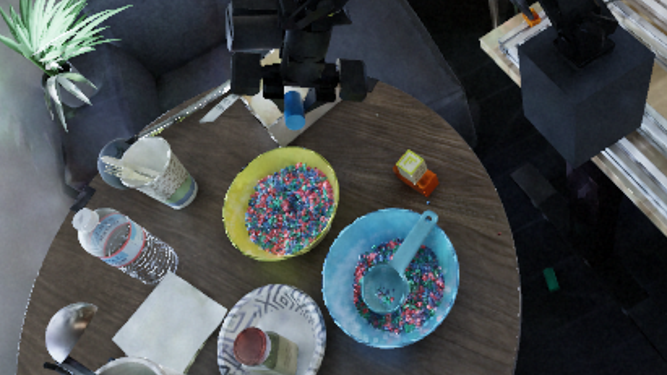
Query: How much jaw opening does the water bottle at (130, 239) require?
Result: Best guess: 6.2 centimeters.
